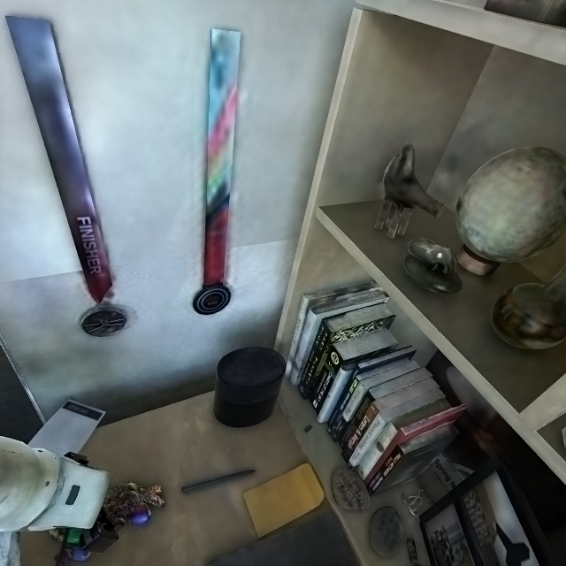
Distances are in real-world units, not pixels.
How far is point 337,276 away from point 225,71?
405mm

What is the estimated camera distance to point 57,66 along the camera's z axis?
0.410 m

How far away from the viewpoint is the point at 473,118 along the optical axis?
23.61 inches

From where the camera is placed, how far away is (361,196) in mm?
606

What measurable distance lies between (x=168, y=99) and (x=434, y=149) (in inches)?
16.78

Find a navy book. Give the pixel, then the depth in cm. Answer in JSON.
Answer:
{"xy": [406, 353], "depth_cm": 71.1}

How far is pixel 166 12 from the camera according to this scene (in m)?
0.428

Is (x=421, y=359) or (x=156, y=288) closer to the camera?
(x=156, y=288)

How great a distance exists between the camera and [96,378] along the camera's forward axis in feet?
2.582

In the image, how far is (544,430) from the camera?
1.089 ft

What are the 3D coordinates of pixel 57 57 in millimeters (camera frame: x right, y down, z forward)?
(-254, -254, 412)

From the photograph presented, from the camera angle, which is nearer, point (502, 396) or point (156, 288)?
point (502, 396)

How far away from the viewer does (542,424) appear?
0.321m

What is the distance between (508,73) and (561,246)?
26.8 centimetres

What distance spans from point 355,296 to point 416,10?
1.655 ft

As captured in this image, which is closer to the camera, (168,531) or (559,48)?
(559,48)

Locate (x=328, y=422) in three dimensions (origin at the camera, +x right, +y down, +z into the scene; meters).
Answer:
(0.101, 0.308, 0.805)

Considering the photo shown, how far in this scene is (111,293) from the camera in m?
0.657

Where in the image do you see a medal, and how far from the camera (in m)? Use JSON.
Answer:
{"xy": [28, 31], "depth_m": 0.380}

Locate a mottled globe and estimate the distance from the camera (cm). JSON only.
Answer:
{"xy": [510, 192], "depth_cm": 40.6}
